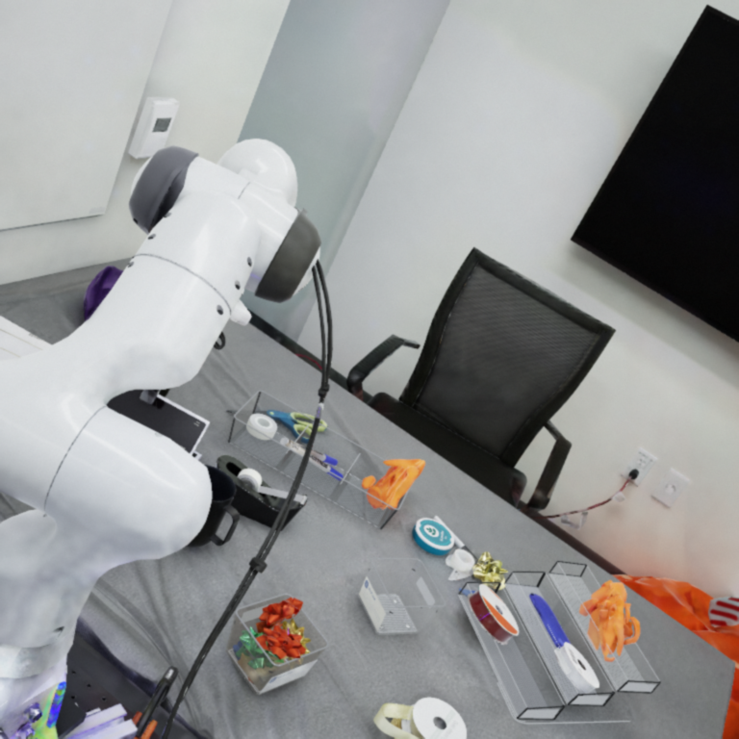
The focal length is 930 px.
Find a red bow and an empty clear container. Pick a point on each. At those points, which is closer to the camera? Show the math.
Red bow: at (268, 617), depth ~ 124.4 cm
Empty clear container: at (393, 595), depth ~ 151.4 cm
Compare the depths: 124.4 < 151.4
Closer: red bow
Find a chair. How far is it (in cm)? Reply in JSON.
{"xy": [488, 327], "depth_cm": 256.9}
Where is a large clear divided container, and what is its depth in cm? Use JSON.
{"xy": [552, 704], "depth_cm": 144.6}
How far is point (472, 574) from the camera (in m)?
1.66
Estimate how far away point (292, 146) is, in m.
3.29
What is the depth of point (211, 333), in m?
0.89
